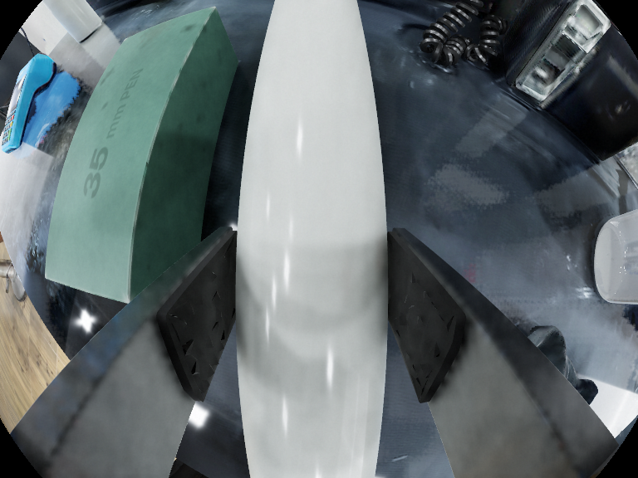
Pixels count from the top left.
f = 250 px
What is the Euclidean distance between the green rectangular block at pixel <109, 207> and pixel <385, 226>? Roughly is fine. About 10cm
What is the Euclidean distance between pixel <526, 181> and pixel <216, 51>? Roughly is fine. About 21cm
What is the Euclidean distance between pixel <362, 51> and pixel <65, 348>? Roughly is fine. About 28cm
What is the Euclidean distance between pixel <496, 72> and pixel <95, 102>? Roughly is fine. About 28cm
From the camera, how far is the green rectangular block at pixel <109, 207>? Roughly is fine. About 7cm
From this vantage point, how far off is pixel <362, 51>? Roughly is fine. About 7cm
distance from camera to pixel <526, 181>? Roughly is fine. About 12cm
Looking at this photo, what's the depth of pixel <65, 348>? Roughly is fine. About 12cm
